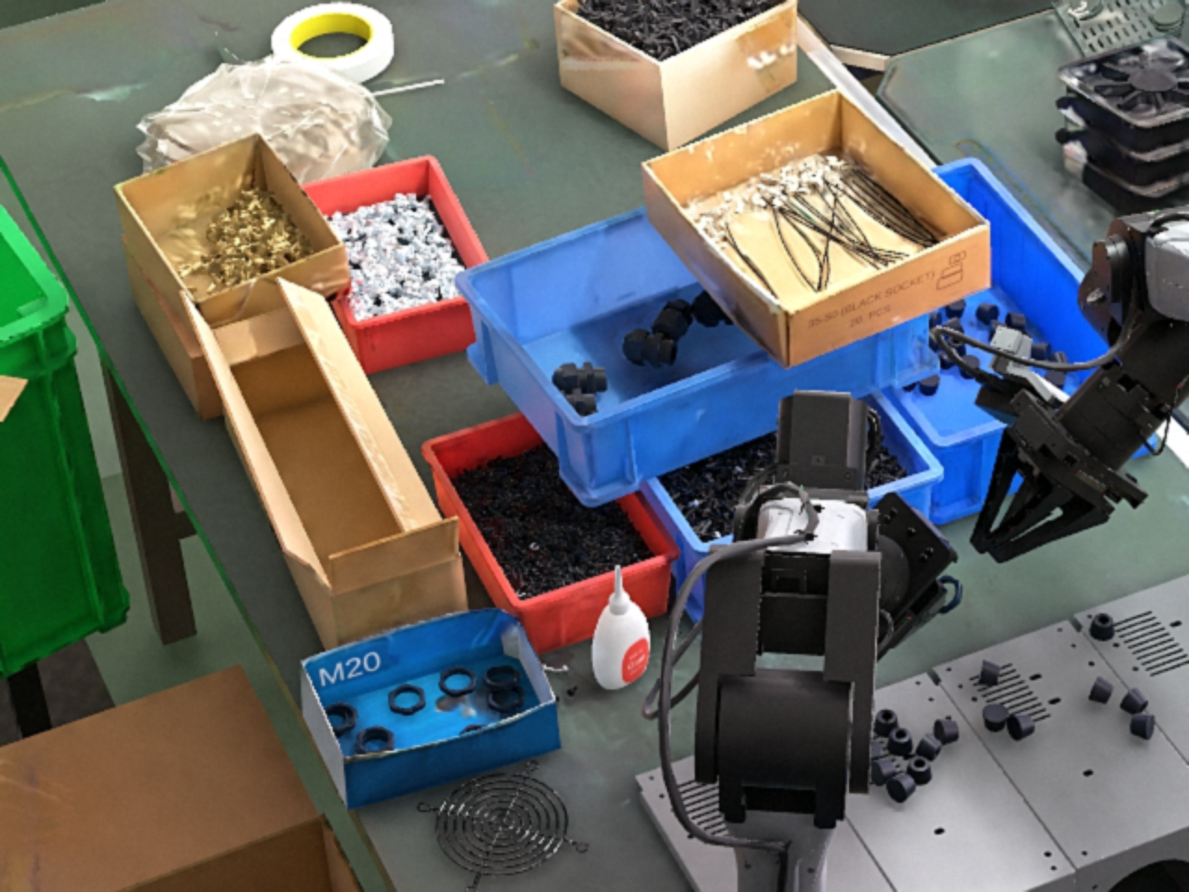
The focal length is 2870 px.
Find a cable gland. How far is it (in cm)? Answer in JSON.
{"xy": [649, 346], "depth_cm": 216.3}
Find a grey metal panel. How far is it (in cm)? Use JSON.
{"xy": [1123, 827], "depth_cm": 192.2}
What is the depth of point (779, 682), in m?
1.48
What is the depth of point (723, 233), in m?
2.15
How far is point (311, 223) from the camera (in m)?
2.32
